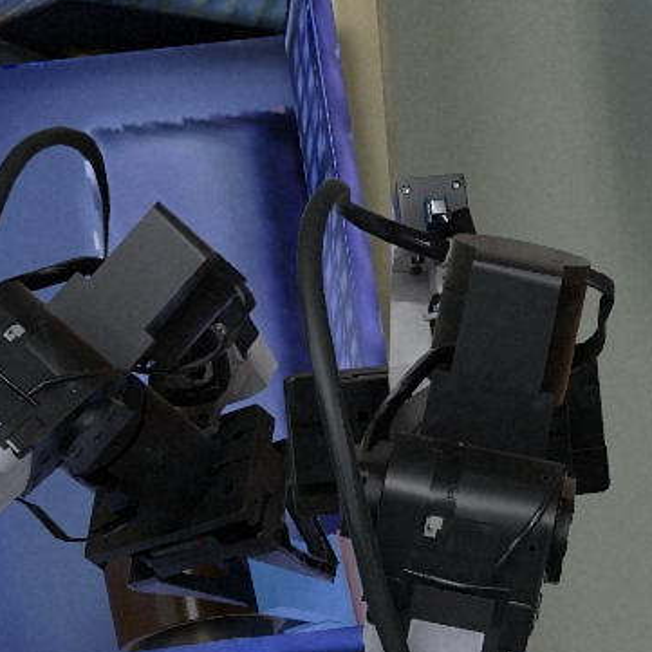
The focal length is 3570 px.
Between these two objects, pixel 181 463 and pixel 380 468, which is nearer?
pixel 380 468

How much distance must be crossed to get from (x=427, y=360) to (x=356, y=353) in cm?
44.2

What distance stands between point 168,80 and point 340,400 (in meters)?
0.691

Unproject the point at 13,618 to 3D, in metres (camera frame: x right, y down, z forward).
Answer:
(-0.167, 0.157, 1.908)

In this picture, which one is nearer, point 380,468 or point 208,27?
point 380,468

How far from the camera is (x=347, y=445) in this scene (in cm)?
133.8

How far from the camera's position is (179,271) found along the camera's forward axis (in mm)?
1640

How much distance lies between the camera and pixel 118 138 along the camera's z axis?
1.996 m

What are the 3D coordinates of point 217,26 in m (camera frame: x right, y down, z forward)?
(-0.061, -0.167, 1.998)

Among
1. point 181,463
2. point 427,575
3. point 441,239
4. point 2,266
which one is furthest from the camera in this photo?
point 2,266

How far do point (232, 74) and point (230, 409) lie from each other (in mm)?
196

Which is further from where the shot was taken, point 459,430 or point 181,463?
point 181,463

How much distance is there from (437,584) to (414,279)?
21.6 cm

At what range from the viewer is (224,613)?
5.977 ft

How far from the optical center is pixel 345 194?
56.53 inches

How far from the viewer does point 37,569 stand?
1.917 meters

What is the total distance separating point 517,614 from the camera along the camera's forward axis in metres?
1.350

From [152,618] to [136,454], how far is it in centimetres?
17.0

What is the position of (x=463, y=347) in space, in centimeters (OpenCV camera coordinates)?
(5.4, 0.8, 140.0)

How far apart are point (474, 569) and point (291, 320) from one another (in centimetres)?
62.4

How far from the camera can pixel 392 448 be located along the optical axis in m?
1.362

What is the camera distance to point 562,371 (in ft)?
4.687

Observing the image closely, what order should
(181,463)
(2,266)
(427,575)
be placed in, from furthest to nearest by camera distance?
(2,266), (181,463), (427,575)
